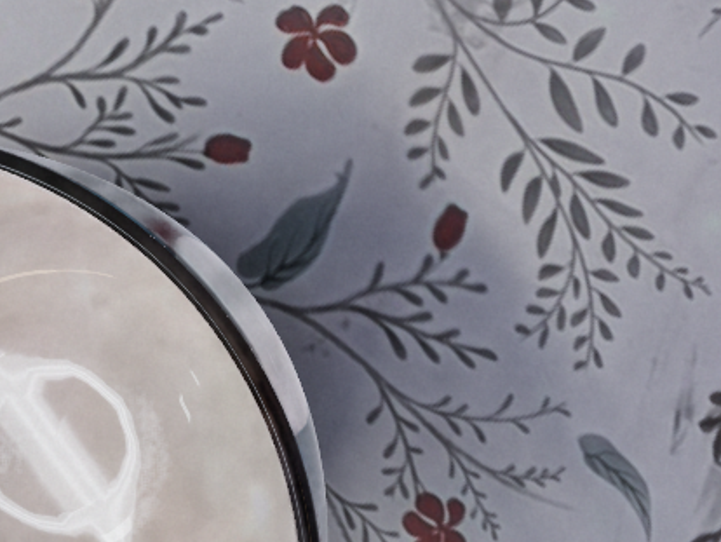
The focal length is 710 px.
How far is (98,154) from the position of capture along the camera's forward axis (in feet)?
0.482

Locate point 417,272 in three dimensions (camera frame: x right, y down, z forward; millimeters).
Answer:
(12, 0, 149)

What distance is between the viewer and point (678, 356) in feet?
0.492

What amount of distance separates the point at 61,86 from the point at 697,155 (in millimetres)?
134

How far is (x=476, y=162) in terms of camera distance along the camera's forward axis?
0.147 meters

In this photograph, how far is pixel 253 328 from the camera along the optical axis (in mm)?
94

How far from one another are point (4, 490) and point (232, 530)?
0.159 feet

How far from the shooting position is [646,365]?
15.0 centimetres

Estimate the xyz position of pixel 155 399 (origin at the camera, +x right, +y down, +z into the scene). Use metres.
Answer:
(-0.041, 0.026, 0.141)

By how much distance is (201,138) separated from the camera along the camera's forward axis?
0.147 metres

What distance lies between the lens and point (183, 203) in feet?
0.484

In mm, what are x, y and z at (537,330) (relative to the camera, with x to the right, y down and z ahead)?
(37, 12, 150)

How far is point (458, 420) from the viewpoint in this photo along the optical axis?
151 millimetres

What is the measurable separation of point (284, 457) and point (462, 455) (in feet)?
0.241

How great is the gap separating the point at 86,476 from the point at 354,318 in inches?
2.47

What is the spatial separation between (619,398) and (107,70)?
0.127 meters

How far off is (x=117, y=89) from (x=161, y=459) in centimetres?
7.7

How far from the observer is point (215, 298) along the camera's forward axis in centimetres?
8.6
